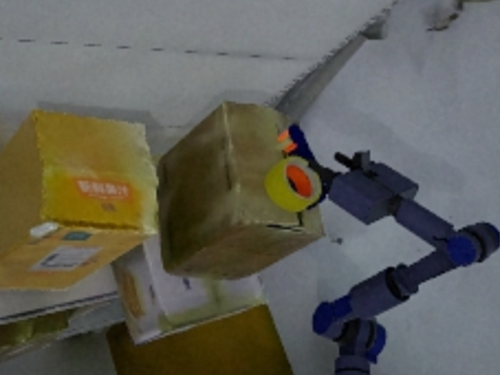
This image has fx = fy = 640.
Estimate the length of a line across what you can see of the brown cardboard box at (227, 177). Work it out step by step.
Actual size ≈ 35.9 cm
Edge pixels: (212, 110), (250, 275)
Size in pixels = √((250 - 212)² + (275 - 110)²) = 169 px
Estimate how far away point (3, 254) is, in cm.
105.4
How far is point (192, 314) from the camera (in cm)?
129.2
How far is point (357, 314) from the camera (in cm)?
114.4
